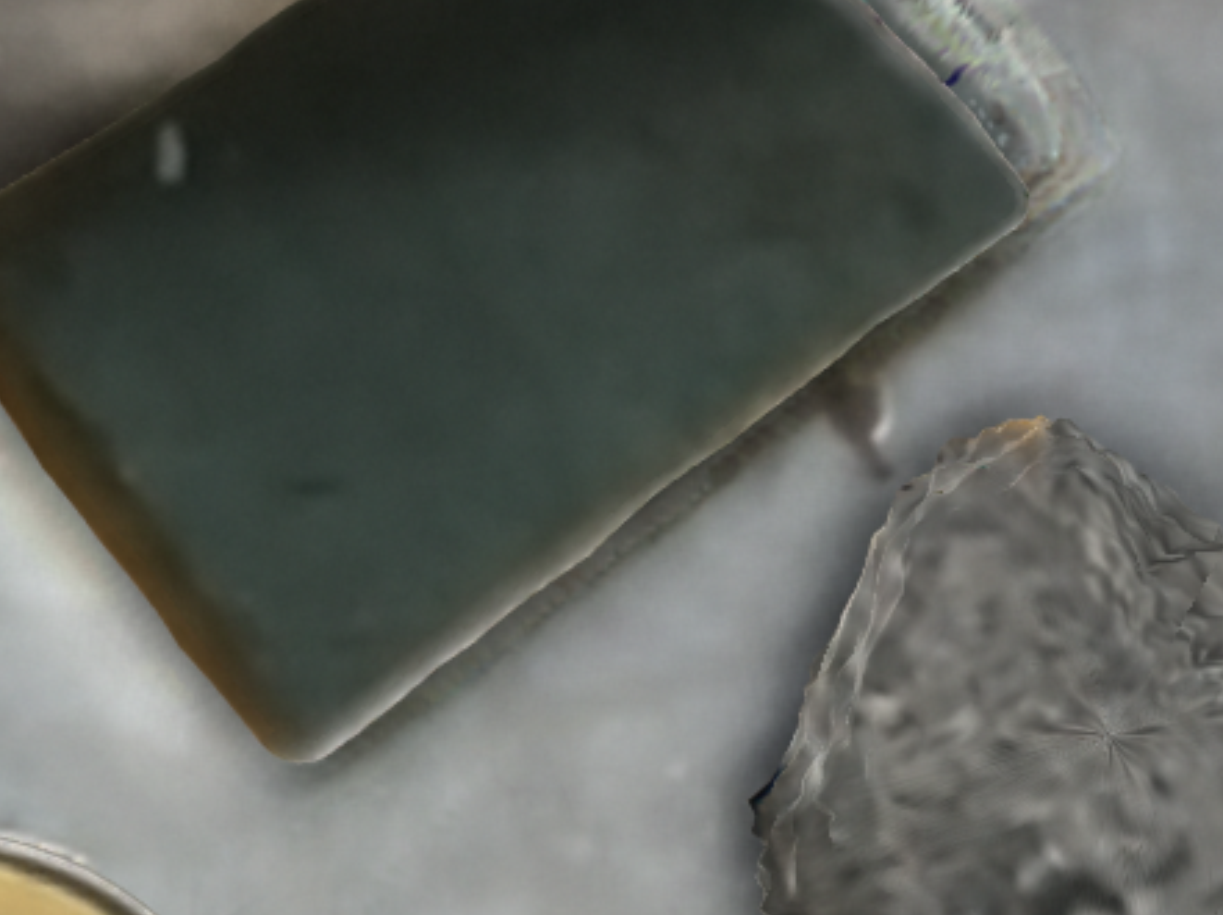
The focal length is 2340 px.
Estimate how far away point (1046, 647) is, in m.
0.285
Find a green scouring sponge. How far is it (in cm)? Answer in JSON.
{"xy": [392, 411], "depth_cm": 28.5}
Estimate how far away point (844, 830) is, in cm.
28.5
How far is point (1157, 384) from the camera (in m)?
0.308
